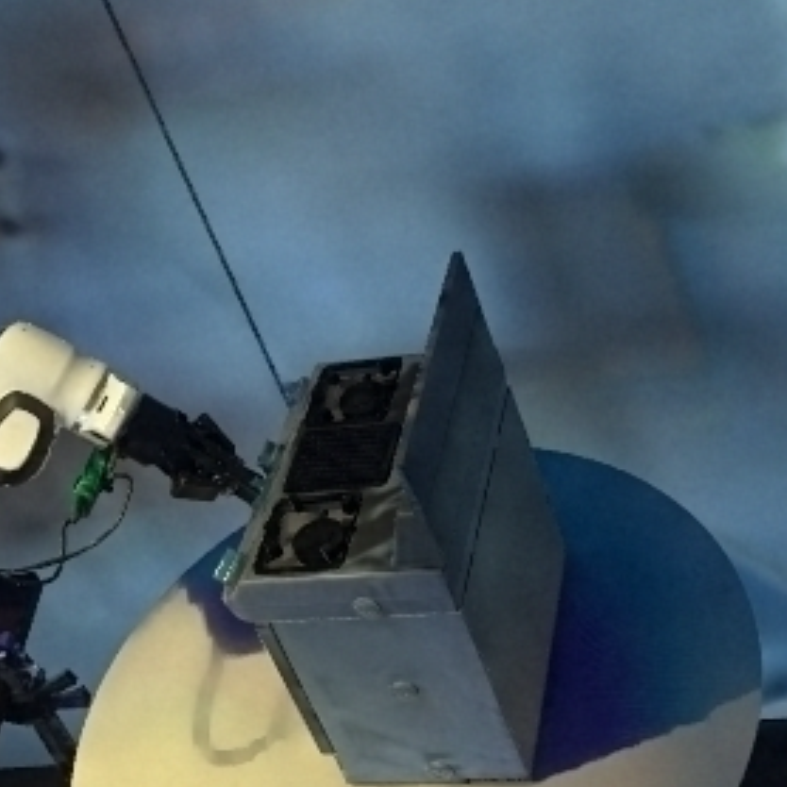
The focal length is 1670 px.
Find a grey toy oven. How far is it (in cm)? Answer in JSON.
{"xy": [389, 587], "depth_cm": 178.7}
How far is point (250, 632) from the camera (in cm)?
229.4
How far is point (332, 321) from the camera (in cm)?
276.4
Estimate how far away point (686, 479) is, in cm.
286.2
